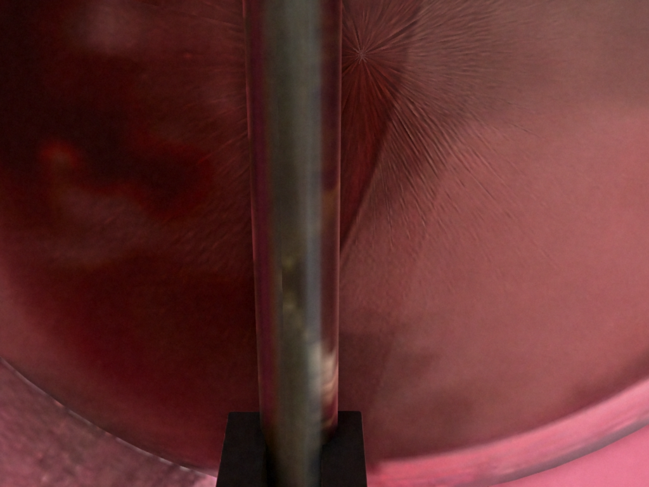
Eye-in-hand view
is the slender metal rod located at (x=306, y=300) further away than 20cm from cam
no
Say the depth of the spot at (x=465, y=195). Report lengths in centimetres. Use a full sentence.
Looking through the camera, the spot at (x=465, y=195) is about 15.1cm away.
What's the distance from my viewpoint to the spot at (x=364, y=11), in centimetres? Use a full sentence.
The spot at (x=364, y=11) lies at roughly 13.7cm from the camera.
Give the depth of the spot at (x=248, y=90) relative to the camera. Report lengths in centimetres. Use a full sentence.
The range from the camera to the spot at (x=248, y=90) is 11.5cm.
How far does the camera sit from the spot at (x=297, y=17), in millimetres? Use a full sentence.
The spot at (x=297, y=17) has a depth from the camera of 105mm.
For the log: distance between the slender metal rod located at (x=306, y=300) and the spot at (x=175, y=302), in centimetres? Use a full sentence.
The direct distance between the slender metal rod located at (x=306, y=300) and the spot at (x=175, y=302) works out to 5.1cm.
